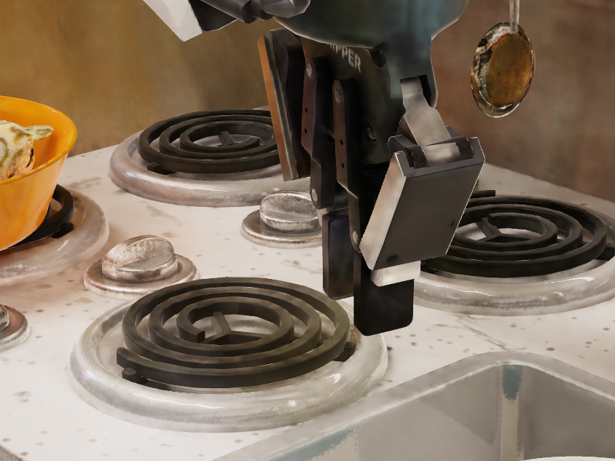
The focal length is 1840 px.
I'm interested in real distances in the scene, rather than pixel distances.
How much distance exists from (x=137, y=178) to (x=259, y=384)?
0.28 m

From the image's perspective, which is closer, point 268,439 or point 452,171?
point 452,171

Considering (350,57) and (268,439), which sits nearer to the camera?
(350,57)

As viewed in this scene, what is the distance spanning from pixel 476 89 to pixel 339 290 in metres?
0.23

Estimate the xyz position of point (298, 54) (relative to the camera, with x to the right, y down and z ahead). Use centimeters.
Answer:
(-0.4, -6.8, 71.5)

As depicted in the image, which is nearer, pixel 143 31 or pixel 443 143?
pixel 443 143

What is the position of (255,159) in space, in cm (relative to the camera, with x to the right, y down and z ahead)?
(-2.8, -3.8, 98.3)

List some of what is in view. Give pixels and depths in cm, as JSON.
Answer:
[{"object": "hob knob", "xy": [151, 256], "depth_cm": 86.9}, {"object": "utensil", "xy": [495, 79], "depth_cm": 92.5}]

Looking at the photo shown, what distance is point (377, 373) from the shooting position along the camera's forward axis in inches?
29.90

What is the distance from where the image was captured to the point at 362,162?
2.197ft

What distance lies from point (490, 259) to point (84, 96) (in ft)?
1.00

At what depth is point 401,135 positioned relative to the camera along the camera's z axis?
64.0 cm

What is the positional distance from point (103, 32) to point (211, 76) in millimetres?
86

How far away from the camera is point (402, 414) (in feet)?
2.42

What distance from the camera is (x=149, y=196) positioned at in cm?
97.8

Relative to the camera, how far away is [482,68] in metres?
0.93

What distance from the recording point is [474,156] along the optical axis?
0.63 meters

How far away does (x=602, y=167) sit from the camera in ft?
3.15
